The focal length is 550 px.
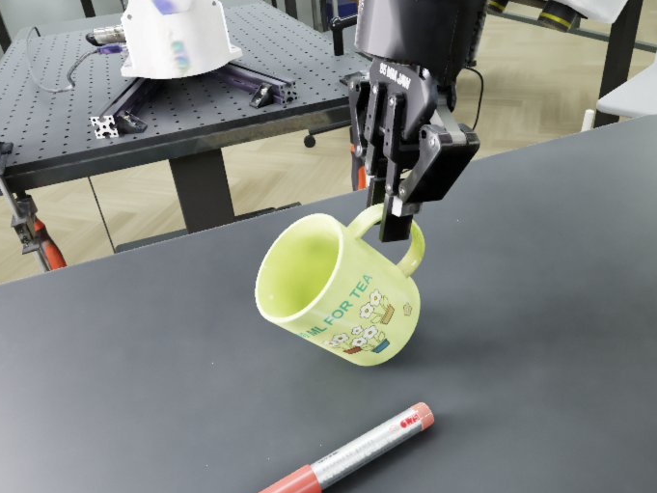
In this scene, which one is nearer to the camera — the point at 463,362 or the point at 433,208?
the point at 463,362

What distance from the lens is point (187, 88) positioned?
2.954 ft

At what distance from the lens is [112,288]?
556 mm

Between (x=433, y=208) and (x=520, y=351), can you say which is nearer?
(x=520, y=351)

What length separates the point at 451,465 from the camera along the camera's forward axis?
36.5cm

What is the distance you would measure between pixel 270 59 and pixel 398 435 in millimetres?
808

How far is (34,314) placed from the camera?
1.751 ft

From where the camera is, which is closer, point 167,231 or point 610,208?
point 610,208

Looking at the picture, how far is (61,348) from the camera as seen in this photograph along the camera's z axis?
0.489 meters

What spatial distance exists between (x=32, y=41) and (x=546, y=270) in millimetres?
1360

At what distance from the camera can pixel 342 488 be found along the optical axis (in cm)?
35.8

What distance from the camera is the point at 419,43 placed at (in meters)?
0.300

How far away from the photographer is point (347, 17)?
0.950 metres

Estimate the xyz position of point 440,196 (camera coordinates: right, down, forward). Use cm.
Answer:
(7.1, -3.2, 34.8)

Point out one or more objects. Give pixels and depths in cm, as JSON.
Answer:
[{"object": "marker", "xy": [348, 458], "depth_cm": 35.6}, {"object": "yellow green mug", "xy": [338, 290], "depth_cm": 36.4}]

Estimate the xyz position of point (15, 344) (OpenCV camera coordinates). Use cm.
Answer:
(-28.1, 8.8, 49.9)

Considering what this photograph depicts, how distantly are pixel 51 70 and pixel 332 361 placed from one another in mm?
945

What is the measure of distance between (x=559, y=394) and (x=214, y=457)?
0.815ft
